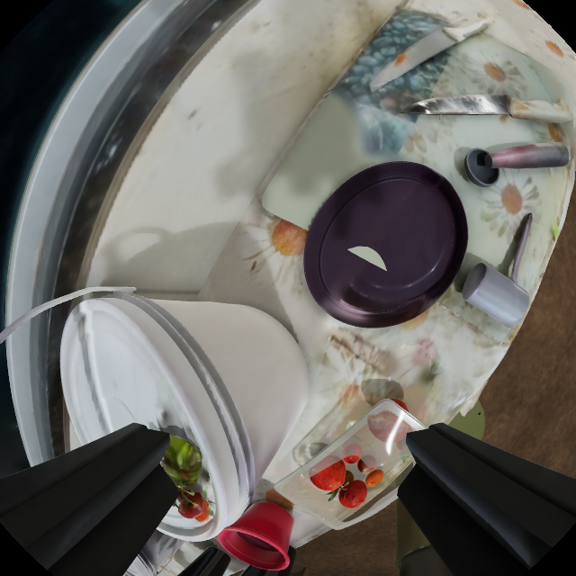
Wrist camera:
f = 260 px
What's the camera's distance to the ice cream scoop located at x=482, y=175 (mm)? 196
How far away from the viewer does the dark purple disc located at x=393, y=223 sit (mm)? 232
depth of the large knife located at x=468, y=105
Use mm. 190
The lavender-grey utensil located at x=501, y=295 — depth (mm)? 165
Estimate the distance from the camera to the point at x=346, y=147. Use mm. 245
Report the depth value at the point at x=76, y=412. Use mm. 154
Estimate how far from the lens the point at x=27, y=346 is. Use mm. 163
